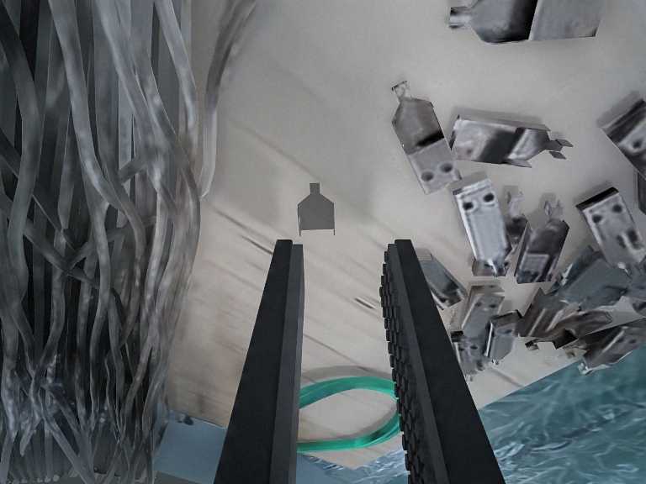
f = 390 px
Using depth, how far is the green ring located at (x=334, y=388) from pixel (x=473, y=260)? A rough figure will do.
Roughly 9 cm
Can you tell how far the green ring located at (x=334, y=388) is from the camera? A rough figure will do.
Roughly 19 cm
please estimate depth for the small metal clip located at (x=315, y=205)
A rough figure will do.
Roughly 13 cm
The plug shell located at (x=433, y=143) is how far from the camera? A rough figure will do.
Roughly 11 cm
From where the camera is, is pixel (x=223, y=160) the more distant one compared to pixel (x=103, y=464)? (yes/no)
No
